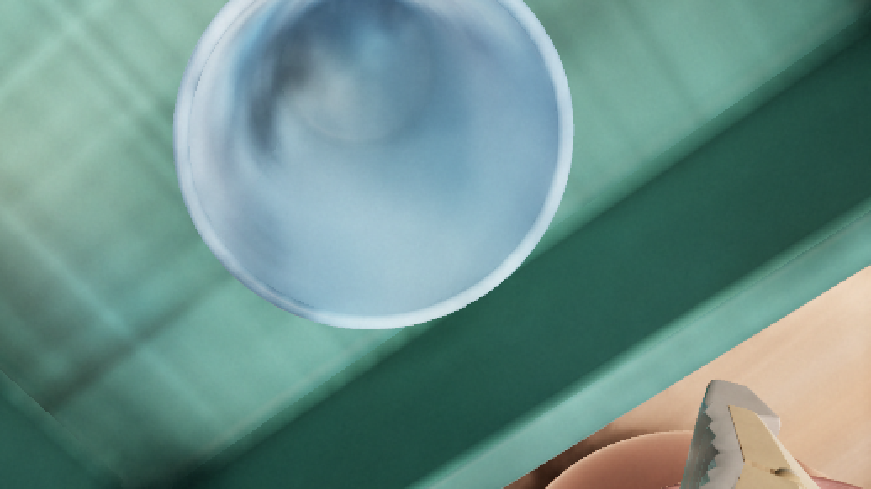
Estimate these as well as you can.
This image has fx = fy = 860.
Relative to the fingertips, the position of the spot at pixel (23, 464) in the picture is lower.
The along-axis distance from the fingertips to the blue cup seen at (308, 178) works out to 0.07 meters.
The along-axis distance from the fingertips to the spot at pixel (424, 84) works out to 0.10 meters.
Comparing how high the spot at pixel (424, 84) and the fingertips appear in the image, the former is higher.
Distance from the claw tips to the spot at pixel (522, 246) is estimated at 0.05 meters.
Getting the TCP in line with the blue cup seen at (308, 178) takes 0.01 meters to the left and 0.02 meters up.
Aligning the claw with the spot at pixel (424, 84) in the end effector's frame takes 0.03 meters to the right and 0.04 meters up.
